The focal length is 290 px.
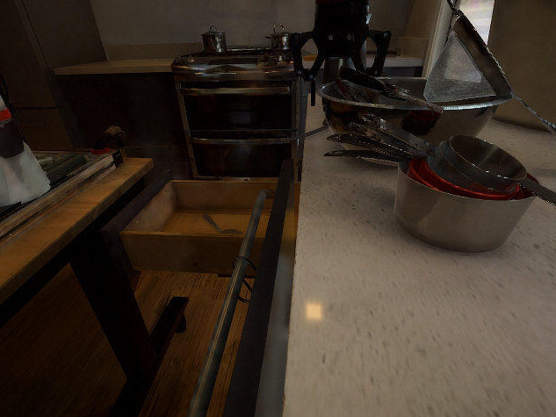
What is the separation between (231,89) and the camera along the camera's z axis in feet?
5.547

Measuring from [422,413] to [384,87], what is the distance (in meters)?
0.268

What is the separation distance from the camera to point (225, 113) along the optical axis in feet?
5.971

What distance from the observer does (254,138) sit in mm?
1889

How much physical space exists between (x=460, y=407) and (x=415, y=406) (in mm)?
19

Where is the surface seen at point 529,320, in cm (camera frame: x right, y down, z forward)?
(13.4, 6.0, 15.6)

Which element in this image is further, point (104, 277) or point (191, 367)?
point (191, 367)

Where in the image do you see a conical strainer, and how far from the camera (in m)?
(451,75), 0.278 m

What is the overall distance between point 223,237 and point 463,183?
1.569ft

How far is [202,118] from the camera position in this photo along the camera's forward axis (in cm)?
184.3

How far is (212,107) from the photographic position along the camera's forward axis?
1.806m

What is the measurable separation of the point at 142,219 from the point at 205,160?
135.7 cm

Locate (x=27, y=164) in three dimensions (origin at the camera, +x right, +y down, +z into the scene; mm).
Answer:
(-483, -85, 560)

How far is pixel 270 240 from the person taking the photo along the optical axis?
28.8cm

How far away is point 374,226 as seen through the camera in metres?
0.235

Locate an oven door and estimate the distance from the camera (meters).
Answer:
(283, 111), 1.792 meters

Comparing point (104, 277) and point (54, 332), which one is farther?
point (54, 332)

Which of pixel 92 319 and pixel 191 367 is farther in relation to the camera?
pixel 92 319

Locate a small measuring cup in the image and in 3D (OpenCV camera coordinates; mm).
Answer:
(509, 171), at (165, -26, 208)

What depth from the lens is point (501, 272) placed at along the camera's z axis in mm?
187
